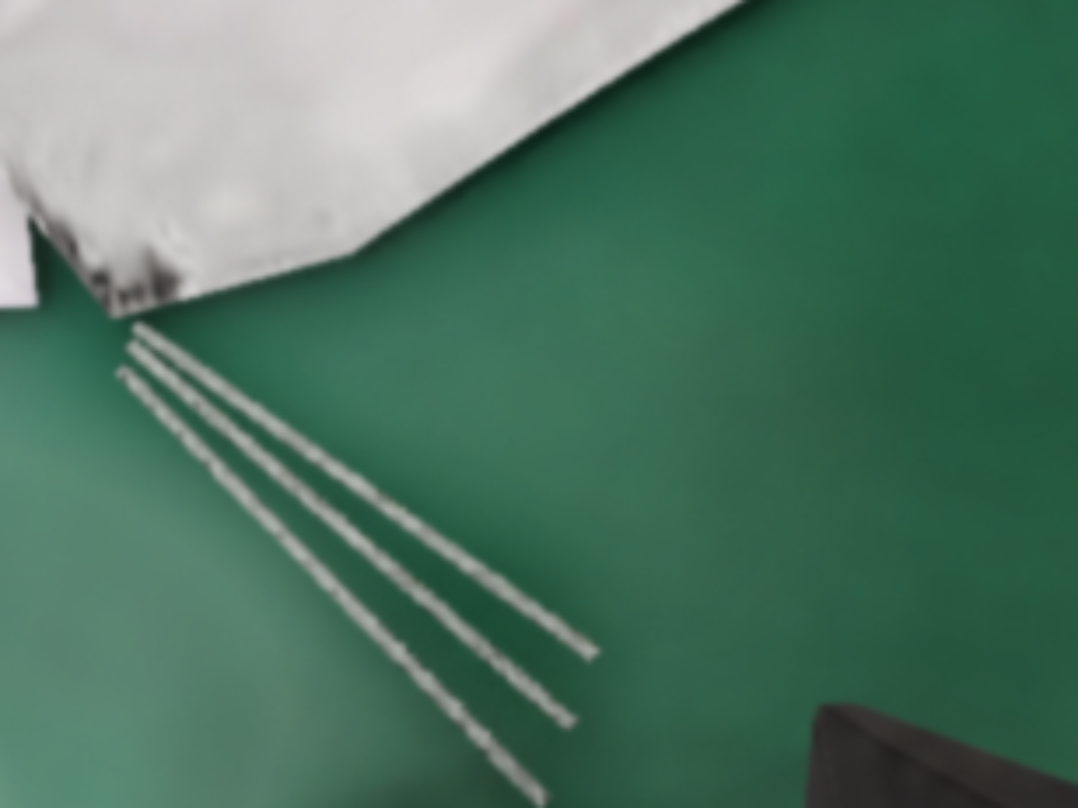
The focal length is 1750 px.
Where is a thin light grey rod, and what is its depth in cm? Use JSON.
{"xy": [523, 680], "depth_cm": 23.9}
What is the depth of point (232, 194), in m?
0.25
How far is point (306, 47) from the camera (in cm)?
24.3
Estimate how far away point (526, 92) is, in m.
0.25
